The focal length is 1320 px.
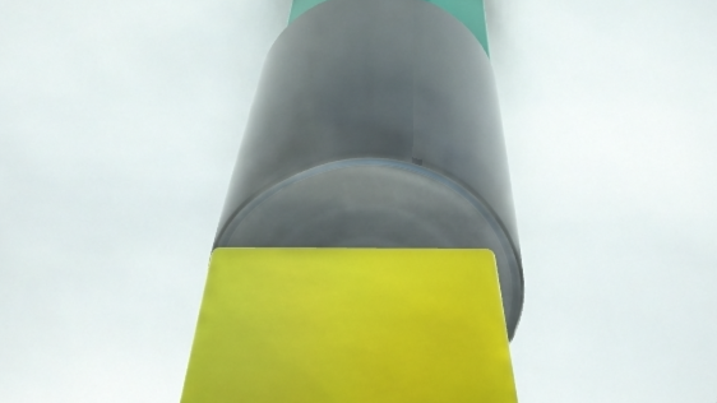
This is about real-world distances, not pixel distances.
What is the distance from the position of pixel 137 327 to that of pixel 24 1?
82 mm

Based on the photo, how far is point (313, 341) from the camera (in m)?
0.121

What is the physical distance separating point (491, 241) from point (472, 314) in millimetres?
53

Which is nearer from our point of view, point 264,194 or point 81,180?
point 264,194

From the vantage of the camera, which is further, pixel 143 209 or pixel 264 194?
pixel 143 209

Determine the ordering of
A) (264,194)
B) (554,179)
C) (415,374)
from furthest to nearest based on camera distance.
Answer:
(554,179)
(264,194)
(415,374)

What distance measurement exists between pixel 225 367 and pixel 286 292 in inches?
0.53

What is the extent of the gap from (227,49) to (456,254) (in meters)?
0.149

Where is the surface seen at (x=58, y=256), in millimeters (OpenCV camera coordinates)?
(-68, 13, 302)

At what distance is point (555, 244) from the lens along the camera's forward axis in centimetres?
29.5

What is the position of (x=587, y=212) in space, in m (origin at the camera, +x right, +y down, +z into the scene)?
(0.051, 0.002, 0.291)

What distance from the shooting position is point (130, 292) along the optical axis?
306 mm

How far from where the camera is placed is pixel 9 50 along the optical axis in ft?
0.910

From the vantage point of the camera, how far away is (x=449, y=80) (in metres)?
0.199

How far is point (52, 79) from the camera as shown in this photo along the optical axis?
0.280m

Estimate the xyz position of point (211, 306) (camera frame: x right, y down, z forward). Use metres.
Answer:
(-0.014, 0.010, 0.126)

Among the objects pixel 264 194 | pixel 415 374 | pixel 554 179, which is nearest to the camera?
pixel 415 374

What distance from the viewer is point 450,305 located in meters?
0.126

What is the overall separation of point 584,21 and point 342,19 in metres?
0.074

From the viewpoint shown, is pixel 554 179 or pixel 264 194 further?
pixel 554 179

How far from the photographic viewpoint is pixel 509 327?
18.4 centimetres

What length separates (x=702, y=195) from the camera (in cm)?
28.8
